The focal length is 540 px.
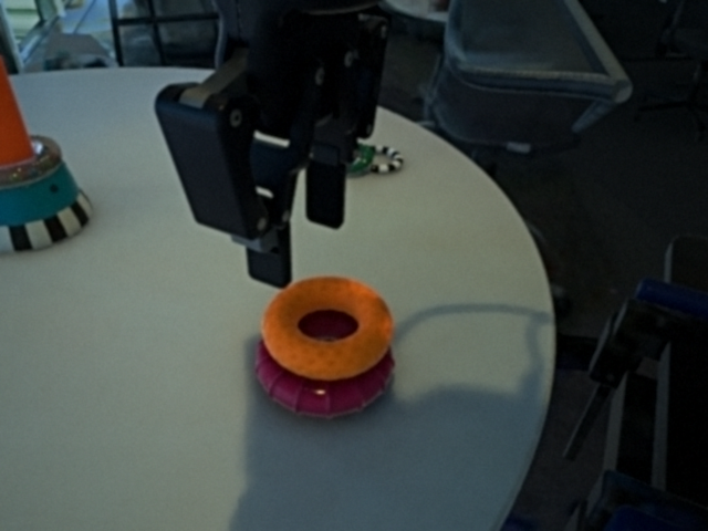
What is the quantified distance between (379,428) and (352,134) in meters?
0.187

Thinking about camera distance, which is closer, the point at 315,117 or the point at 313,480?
the point at 315,117

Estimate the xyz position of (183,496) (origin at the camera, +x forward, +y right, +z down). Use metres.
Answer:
(0.302, -0.096, 0.129)

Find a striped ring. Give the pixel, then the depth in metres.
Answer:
(391, 166), 0.611 metres

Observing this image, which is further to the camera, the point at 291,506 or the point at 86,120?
the point at 86,120

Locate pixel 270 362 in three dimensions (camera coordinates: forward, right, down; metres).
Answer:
(0.355, -0.055, 0.064)

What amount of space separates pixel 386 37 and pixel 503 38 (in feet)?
2.677

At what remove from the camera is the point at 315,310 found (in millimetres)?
395

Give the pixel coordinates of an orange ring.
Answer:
(291, 347)

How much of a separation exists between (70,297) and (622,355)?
474 millimetres

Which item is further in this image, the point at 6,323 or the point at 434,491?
the point at 6,323

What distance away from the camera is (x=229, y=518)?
29.4 centimetres

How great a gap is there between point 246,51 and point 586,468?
1.502 meters

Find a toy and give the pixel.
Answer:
[8, 241]

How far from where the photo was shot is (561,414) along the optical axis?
1537 millimetres

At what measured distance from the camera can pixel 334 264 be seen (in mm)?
475

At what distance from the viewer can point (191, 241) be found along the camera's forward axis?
494mm

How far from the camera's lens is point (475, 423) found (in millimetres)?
349

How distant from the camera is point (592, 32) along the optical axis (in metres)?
0.851

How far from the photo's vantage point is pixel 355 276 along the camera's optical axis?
0.464m
